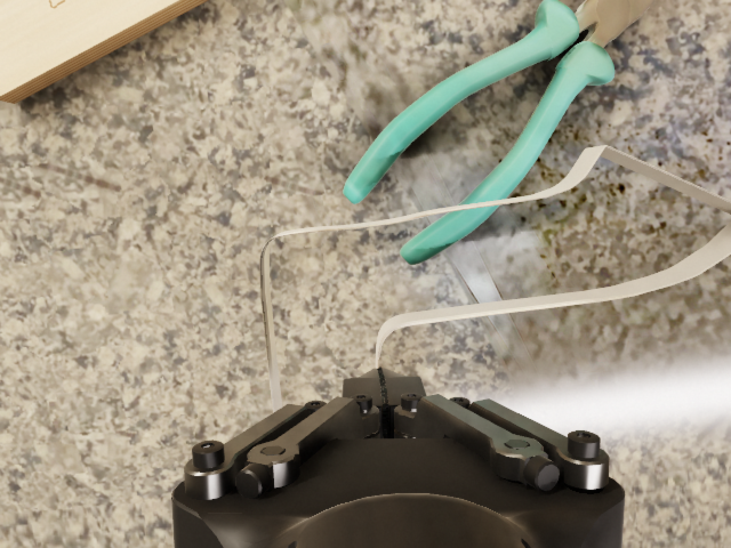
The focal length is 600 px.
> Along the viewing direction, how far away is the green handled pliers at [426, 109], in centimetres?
From where the picture was taken, the green handled pliers at [426, 109] is about 26.0 centimetres away.
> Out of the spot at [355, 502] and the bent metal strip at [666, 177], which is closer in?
Of the spot at [355, 502] and the bent metal strip at [666, 177], the one in front from the camera's view is the spot at [355, 502].
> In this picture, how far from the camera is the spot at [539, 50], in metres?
The estimated depth of the spot at [539, 50] from the camera is 0.258 metres.
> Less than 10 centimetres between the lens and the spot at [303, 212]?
no
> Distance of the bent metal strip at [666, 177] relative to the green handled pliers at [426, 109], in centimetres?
From the green handled pliers at [426, 109] to the bent metal strip at [666, 177] it is 10.0 centimetres.
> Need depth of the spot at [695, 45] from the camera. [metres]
The spot at [695, 45] sits 0.276 metres from the camera.
